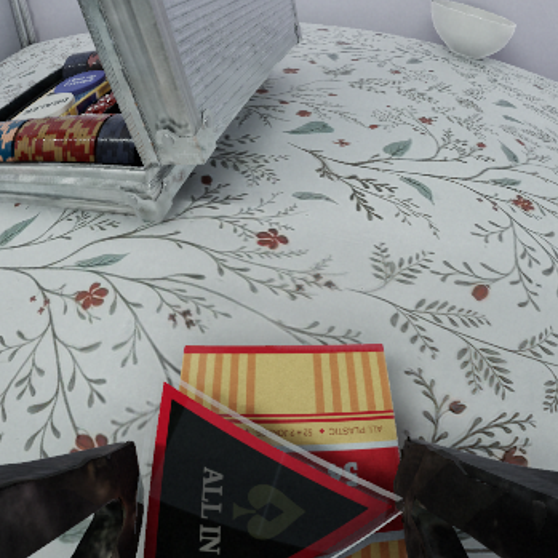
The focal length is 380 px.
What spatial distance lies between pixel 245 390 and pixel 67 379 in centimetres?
7.9

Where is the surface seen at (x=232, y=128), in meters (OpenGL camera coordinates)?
(-0.032, 0.106, -0.254)

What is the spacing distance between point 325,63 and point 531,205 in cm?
25.3

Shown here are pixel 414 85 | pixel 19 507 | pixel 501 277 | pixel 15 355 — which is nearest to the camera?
pixel 19 507

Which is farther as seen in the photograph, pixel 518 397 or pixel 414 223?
pixel 414 223

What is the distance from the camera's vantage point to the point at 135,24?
0.359ft

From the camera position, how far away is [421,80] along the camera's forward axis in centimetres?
33.2

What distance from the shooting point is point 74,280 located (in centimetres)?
16.7

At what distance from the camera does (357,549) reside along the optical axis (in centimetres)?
8.0

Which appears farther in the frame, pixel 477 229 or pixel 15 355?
pixel 477 229

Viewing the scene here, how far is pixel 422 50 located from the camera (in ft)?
1.356

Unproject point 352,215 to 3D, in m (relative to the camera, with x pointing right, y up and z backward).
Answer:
(0.038, 0.033, -0.194)

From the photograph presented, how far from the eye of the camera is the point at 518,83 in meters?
0.370

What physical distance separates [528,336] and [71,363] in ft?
0.649

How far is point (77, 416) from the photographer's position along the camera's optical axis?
12.4 centimetres

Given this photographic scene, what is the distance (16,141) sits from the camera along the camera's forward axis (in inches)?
7.34

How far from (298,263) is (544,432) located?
0.129 meters
